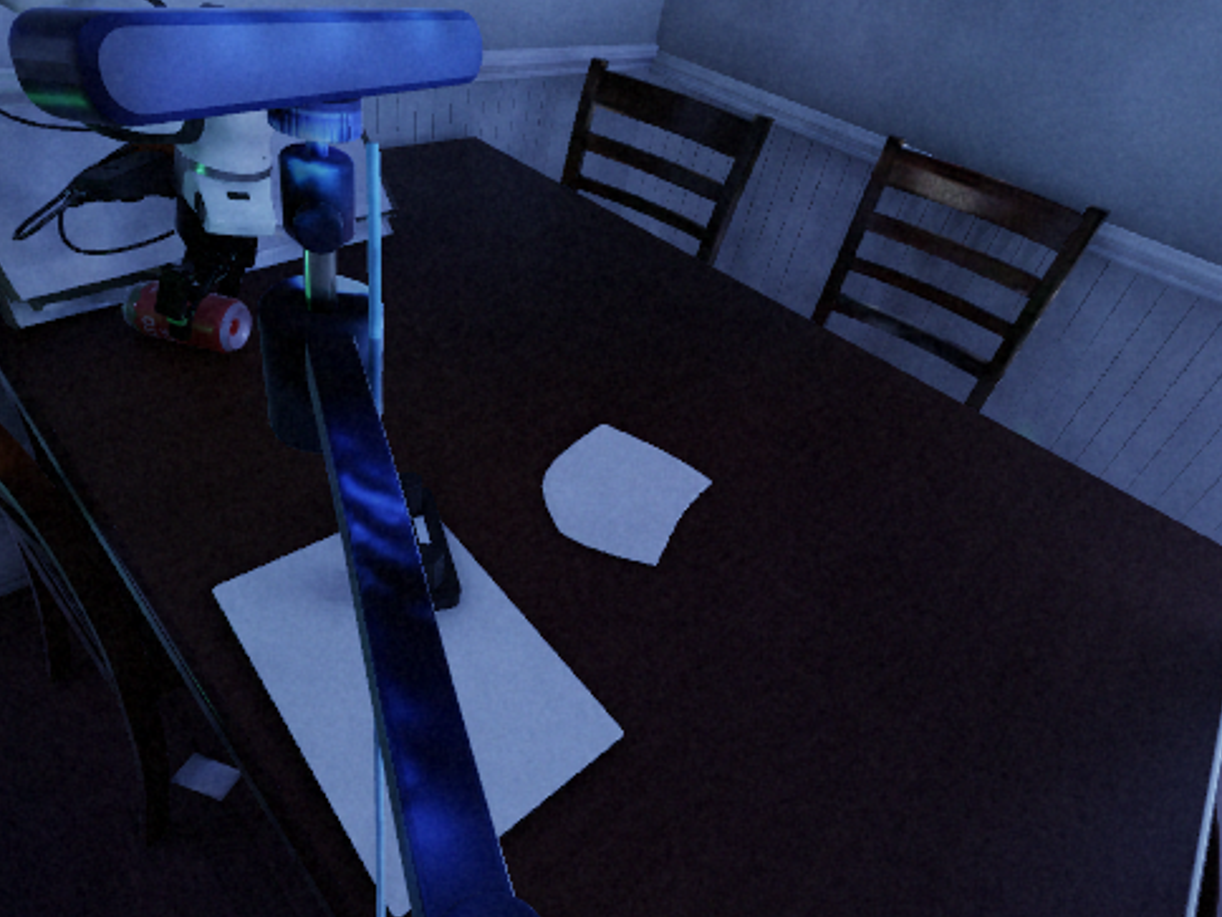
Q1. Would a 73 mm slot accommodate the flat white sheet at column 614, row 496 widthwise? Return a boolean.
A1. False

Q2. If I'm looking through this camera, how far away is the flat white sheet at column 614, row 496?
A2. 789 mm.

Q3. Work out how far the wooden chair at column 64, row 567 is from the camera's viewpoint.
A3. 737 mm.

